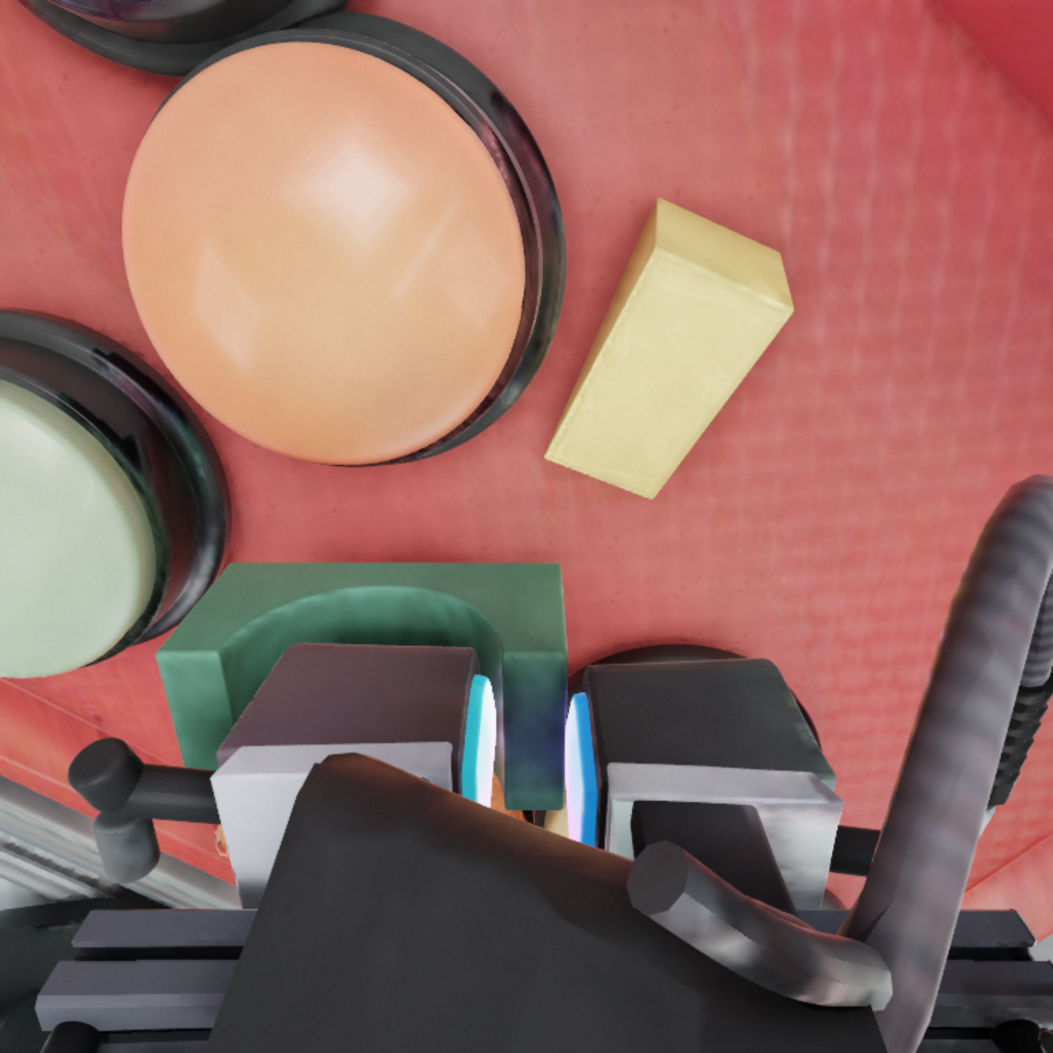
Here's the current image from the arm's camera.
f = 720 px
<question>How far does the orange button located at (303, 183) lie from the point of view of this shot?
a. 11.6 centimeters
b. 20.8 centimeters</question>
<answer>a</answer>
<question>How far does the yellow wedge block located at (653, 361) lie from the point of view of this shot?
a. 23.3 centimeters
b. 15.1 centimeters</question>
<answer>b</answer>
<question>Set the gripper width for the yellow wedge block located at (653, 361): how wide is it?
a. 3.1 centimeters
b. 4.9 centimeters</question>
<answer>a</answer>
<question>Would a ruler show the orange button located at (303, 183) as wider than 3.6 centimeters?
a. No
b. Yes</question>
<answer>b</answer>
